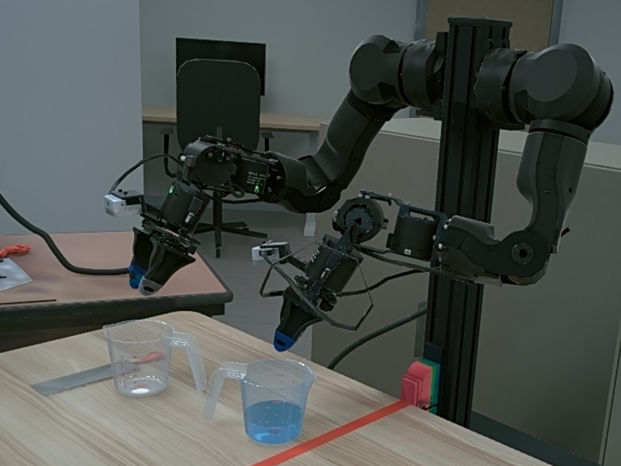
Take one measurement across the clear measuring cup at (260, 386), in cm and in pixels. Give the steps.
Actual size ≈ 10.5 cm
Endpoints: (247, 436), (268, 358)
Size in the image = √((268 - 247)² + (436 - 358)²) = 81 px
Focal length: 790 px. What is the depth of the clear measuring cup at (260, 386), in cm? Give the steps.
Depth = focal length × actual size / size in the image = 790 × 10.5 / 81 = 102.4 cm
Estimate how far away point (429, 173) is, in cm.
183.7
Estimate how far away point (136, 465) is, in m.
0.942
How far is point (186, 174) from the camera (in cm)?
109.0
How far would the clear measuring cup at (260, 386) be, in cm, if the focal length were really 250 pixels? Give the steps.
Depth = focal length × actual size / size in the image = 250 × 10.5 / 81 = 32.4 cm
